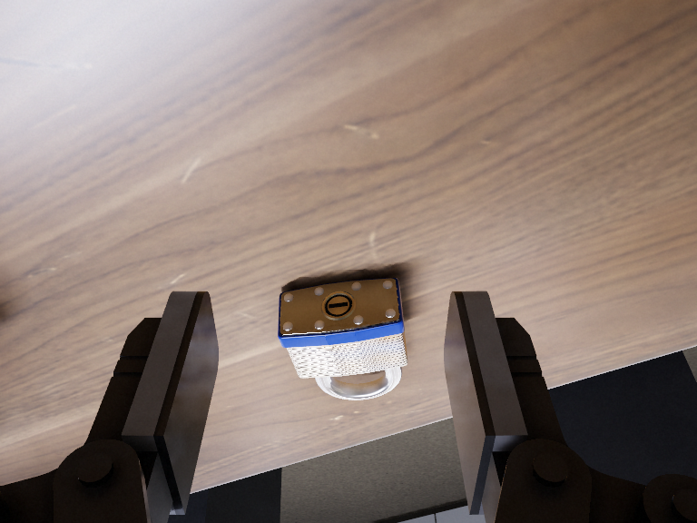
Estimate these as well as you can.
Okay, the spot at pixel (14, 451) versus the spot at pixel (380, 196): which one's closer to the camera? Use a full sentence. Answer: Of the spot at pixel (14, 451) and the spot at pixel (380, 196), the lower depth value goes to the spot at pixel (380, 196).
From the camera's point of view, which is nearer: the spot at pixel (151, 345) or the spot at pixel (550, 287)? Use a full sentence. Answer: Between the spot at pixel (151, 345) and the spot at pixel (550, 287), the one more in the foreground is the spot at pixel (151, 345).
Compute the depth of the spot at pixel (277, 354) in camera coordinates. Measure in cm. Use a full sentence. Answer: The range from the camera to the spot at pixel (277, 354) is 32.4 cm.
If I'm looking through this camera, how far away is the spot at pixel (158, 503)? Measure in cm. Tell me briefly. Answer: The depth of the spot at pixel (158, 503) is 10.6 cm.
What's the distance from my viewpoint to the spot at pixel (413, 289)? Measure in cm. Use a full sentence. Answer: Relative to the camera, the spot at pixel (413, 289) sits at a depth of 29.1 cm.
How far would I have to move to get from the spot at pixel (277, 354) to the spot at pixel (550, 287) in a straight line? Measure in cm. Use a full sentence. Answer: The real-world distance between the spot at pixel (277, 354) and the spot at pixel (550, 287) is approximately 13.2 cm.
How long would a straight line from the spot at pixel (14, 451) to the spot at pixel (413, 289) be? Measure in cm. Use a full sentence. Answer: A string stretched from the spot at pixel (14, 451) to the spot at pixel (413, 289) would measure 26.0 cm.
